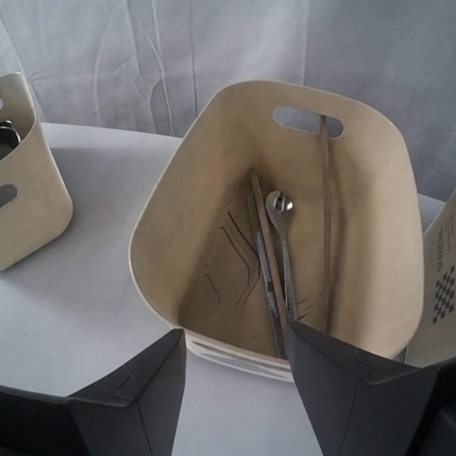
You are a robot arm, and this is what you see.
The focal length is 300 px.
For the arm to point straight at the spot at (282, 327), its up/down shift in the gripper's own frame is 7.7 centimeters down.
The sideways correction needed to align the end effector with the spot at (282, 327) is 5.7 centimeters right.
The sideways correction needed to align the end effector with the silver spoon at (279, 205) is 7.3 centimeters right.
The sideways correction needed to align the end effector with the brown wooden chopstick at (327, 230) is 10.2 centimeters right.
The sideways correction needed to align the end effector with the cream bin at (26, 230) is 21.8 centimeters left.
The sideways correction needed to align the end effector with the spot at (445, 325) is 18.7 centimeters right.
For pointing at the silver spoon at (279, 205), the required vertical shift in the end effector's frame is up.
